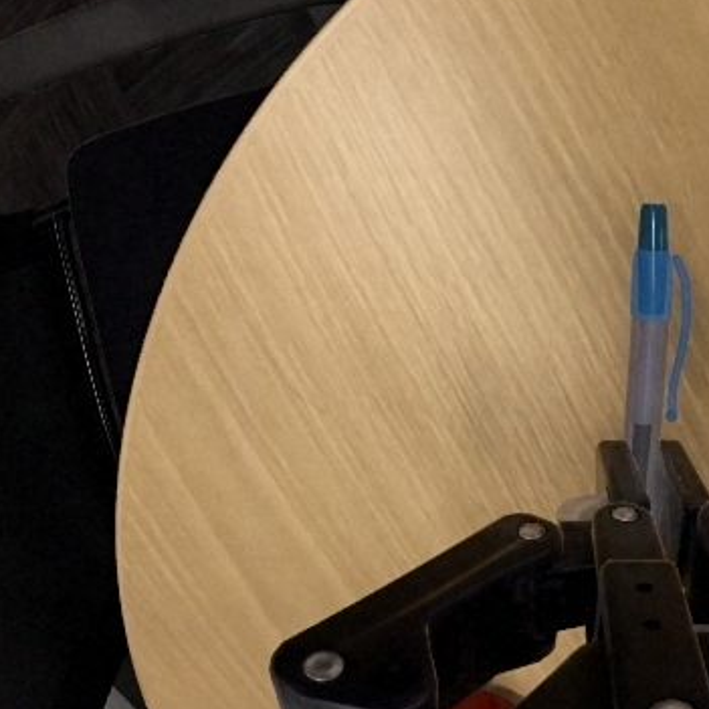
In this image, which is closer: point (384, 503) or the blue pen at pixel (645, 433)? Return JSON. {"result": "blue pen at pixel (645, 433)"}
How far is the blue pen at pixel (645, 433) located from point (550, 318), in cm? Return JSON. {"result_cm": 6.3}
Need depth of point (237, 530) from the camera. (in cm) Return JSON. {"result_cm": 25.1}
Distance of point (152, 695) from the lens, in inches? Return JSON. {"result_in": 11.7}
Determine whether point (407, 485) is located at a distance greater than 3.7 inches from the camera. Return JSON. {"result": true}
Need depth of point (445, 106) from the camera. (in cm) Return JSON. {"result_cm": 18.8}
